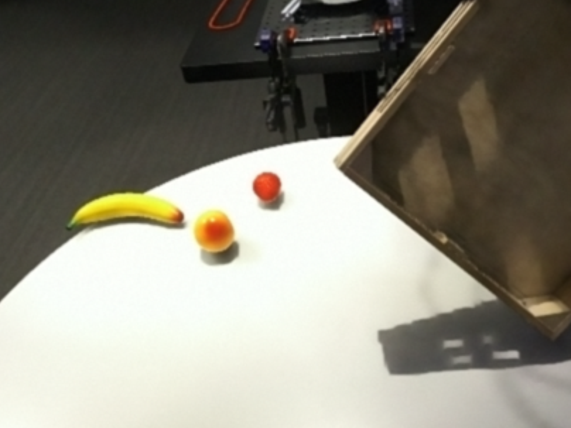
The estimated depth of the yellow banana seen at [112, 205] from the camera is 95 cm.
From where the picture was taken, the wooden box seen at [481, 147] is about 64 cm away.
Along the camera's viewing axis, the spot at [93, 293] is 85 cm out.
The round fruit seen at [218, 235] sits 84 cm from the camera.
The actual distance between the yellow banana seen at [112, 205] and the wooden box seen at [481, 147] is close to 57 cm.
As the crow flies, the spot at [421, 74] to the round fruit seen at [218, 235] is 38 cm.
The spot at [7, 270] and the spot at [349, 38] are 154 cm apart.
